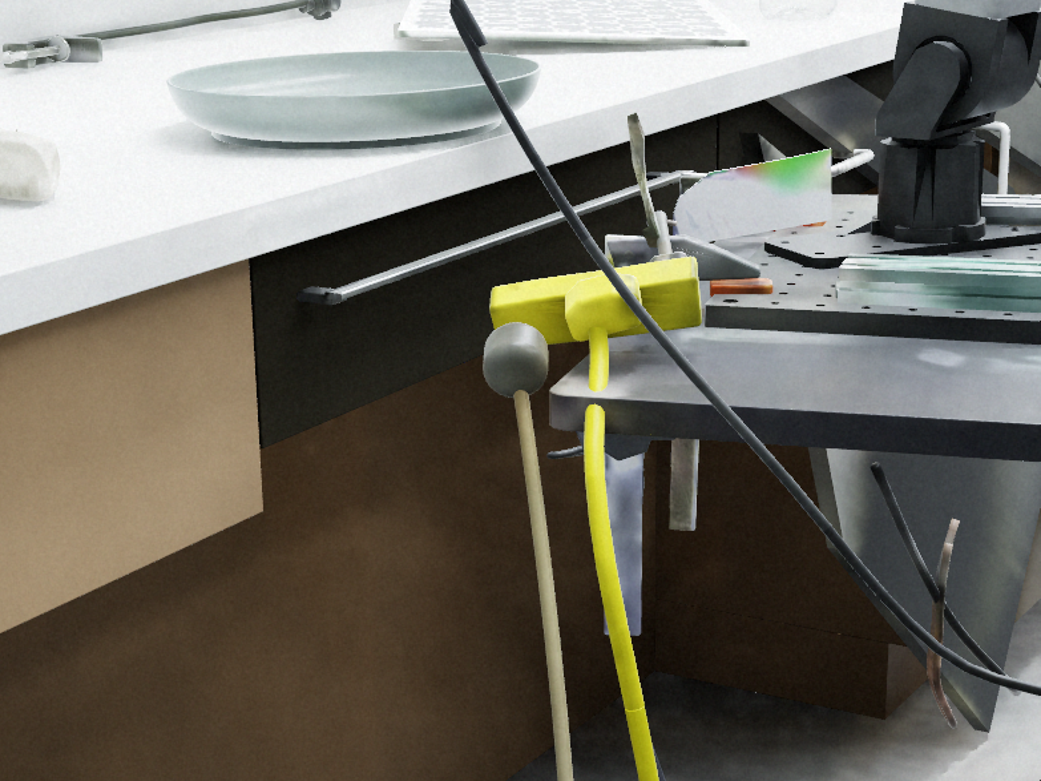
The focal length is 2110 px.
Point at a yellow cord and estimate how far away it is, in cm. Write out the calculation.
Pixel: (626, 665)
Edges: (588, 407), (629, 710)
Apparent size = √((629 - 588)² + (710 - 407)²) = 306 px
Real size ≈ 15.3 cm
Distance = focal length × real size / apparent size = 2110 × 15.3 / 306 = 105.5 cm
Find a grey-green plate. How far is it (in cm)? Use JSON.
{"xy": [442, 95], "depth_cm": 129.9}
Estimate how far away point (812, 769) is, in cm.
243.1
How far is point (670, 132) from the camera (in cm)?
160.4
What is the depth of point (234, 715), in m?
1.971
